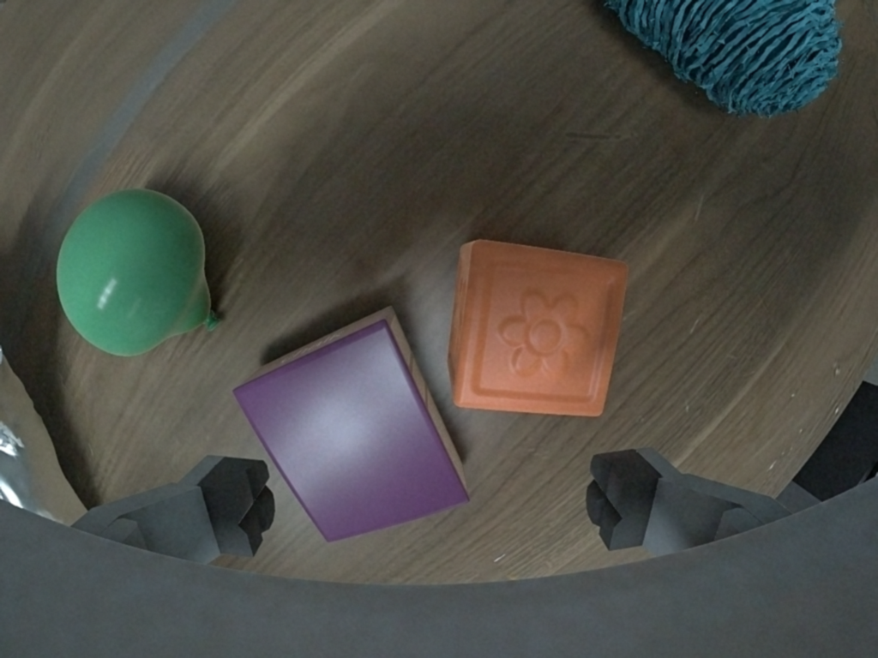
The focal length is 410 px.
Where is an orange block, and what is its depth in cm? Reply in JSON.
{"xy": [548, 355], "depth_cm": 13.2}
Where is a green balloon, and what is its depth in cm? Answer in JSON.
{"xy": [134, 283], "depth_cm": 11.7}
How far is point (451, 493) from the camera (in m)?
0.17
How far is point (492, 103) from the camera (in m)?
0.17
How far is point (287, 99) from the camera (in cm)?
16.4
